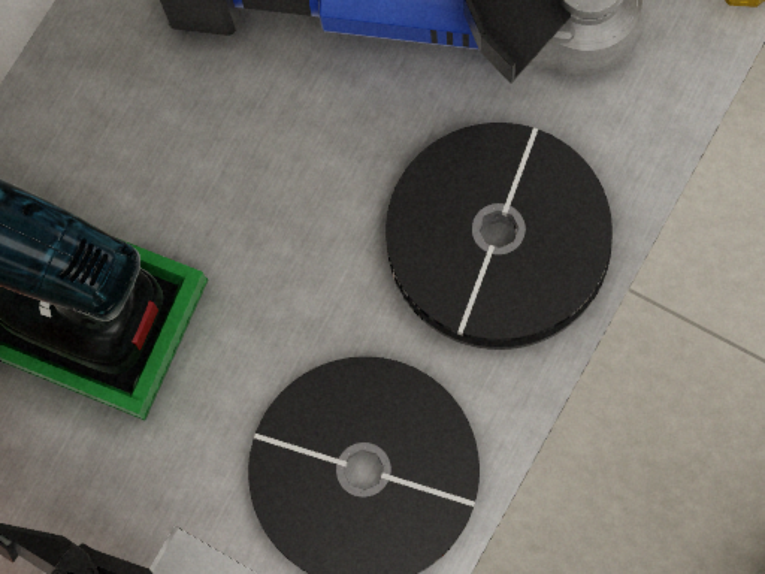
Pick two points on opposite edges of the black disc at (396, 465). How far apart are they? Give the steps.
True size: about 14.0 cm
Endpoints: (248, 465), (479, 465)
Apparent size = 479 - 248 = 231 px
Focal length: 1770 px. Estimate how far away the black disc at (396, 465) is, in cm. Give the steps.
Distance = focal length * true size / apparent size = 1770 * 14.0 / 231 = 107.3 cm
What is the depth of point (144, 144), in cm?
113.5
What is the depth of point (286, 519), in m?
1.061
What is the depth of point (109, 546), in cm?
107.0
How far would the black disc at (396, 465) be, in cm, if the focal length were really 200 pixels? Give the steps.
Distance = focal length * true size / apparent size = 200 * 14.0 / 231 = 12.1 cm
